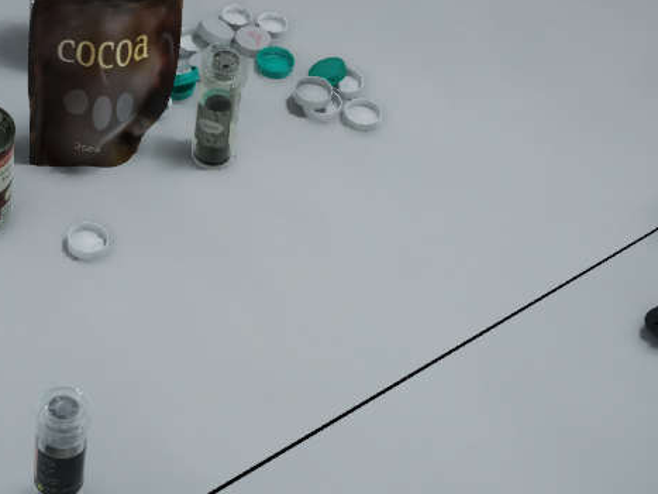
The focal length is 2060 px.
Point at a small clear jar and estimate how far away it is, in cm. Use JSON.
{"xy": [213, 144], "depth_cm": 203.8}
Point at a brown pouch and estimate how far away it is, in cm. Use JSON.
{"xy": [106, 57], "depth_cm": 196.8}
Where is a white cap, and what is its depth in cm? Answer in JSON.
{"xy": [321, 95], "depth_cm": 213.6}
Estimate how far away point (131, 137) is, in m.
2.05
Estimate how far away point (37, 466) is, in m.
1.71
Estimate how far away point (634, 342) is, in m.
1.96
